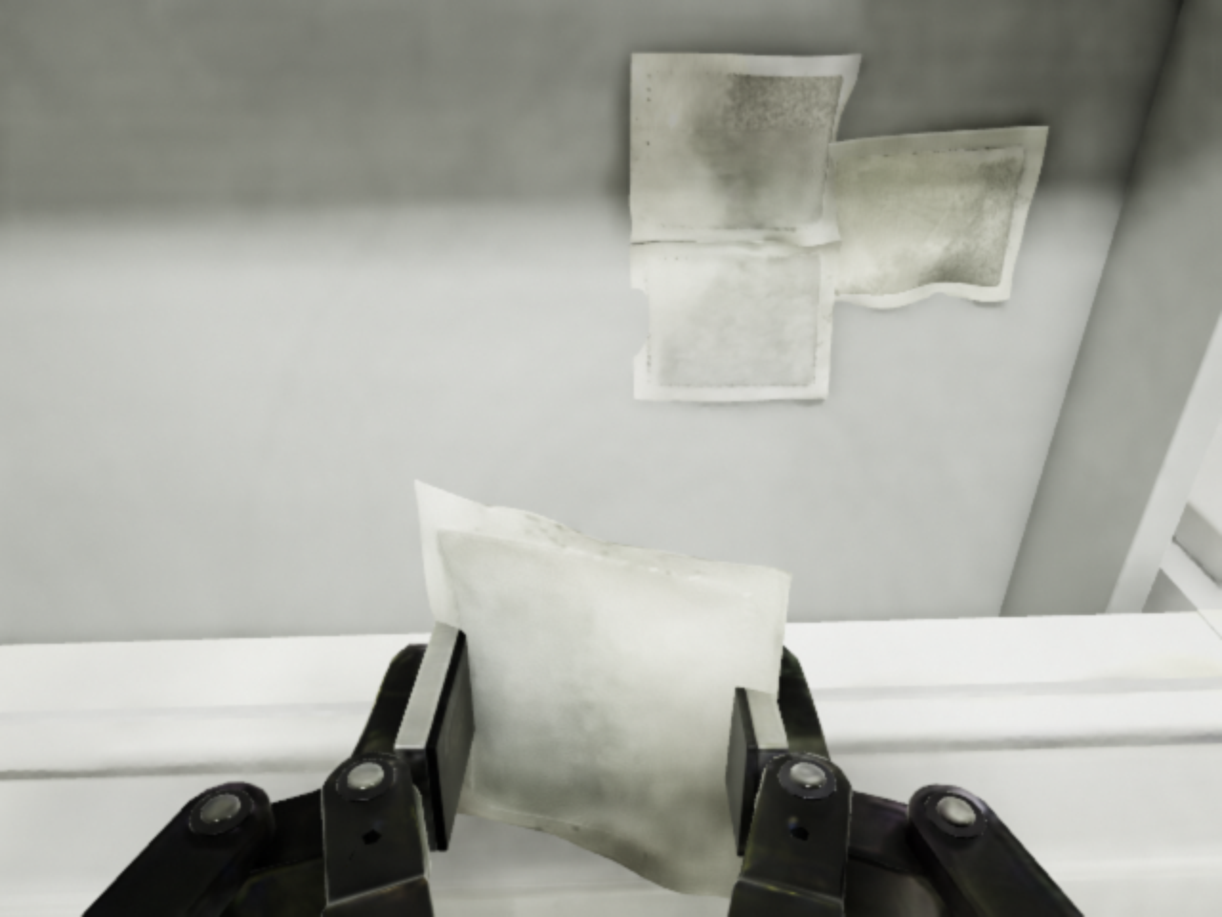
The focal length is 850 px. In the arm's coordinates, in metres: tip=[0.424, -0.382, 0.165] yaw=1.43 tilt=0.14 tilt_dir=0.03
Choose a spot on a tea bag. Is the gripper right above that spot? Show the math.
Tea bag: pixel (948, 209)
Going straight down, the gripper lands at: (590, 299)
Error right in the picture ≈ 0.127 m
Error up in the picture ≈ 0.035 m
Picture right, in the arm's axes = (cos(yaw), sin(yaw)) = (cos(1.43), sin(1.43)) = (0.140, 0.990)
Picture up, in the arm's axes = (-sin(yaw), cos(yaw)) = (-0.990, 0.140)
Move = error right * picture right + error up * picture up = 0.127 * (0.140, 0.990) + 0.035 * (-0.990, 0.140) = (-0.017, 0.131) m
Target = tip + move = (0.424, -0.382) + (-0.017, 0.131) = (0.407, -0.251) m
Length of the move = sqrt((-0.017)^2 + 0.131^2) = 0.132 m
Lined up (within 0.02 m)? 0.132 >= 0.02, so no
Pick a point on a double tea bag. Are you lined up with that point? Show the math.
Double tea bag: pixel (747, 170)
Going straight down, the gripper lands at: (590, 299)
Error right in the picture ≈ 0.055 m
Error up in the picture ≈ 0.049 m
Picture right, in the arm's axes = (cos(yaw), sin(yaw)) = (cos(1.43), sin(1.43)) = (0.140, 0.990)
Picture up, in the arm's axes = (-sin(yaw), cos(yaw)) = (-0.990, 0.140)
Move = error right * picture right + error up * picture up = 0.055 * (0.140, 0.990) + 0.049 * (-0.990, 0.140) = (-0.041, 0.061) m
Target = tip + move = (0.424, -0.382) + (-0.041, 0.061) = (0.383, -0.321) m
Length of the move = sqrt((-0.041)^2 + 0.061^2) = 0.073 m
Lined up (within 0.02 m)? 0.073 >= 0.02, so no
